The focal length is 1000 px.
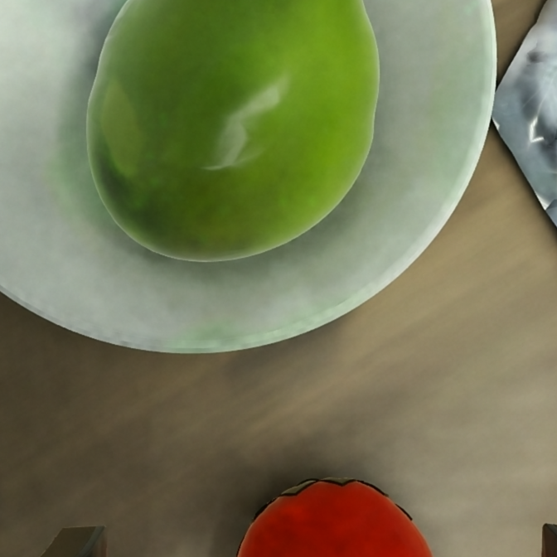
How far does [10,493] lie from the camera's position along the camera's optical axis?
24.0 cm

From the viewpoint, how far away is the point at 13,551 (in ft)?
0.785

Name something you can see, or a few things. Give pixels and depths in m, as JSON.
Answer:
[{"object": "green pear", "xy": [230, 20], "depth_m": 0.183}]

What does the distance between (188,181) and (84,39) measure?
0.228ft

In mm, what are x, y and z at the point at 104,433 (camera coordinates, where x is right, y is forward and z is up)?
(-41, 243, -37)

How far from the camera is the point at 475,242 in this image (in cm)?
25.5

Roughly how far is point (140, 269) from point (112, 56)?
0.045 m

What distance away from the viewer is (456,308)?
253mm

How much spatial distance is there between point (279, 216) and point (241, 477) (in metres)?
0.080

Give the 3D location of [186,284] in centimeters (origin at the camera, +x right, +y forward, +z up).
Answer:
(-1.9, 21.2, -0.1)

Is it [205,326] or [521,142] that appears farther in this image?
[521,142]

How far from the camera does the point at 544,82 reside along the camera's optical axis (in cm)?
25.0

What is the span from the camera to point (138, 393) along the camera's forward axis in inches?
9.65

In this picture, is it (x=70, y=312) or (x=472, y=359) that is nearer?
(x=70, y=312)

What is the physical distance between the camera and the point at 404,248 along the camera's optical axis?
0.648 feet

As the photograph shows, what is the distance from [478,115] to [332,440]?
0.298ft

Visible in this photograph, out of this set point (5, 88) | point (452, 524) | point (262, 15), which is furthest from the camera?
point (452, 524)

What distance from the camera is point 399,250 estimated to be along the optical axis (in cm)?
19.8
